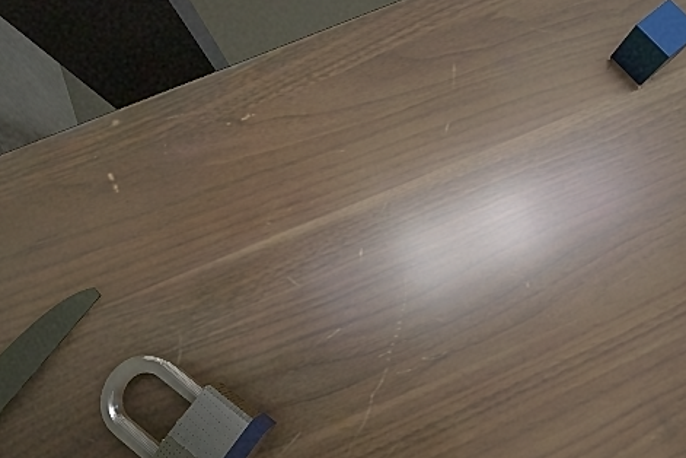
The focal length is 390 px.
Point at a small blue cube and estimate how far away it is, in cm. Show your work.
Position in the image: (670, 34)
Endpoints: (637, 23), (671, 59)
Size in pixels = √((671 - 637)² + (59 - 23)²) = 50 px
Real size ≈ 2.6 cm
Depth = focal length × real size / size in pixels = 390 × 2.6 / 50 = 20.3 cm
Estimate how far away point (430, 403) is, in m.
0.20
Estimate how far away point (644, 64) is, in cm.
21.6
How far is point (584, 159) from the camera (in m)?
0.22
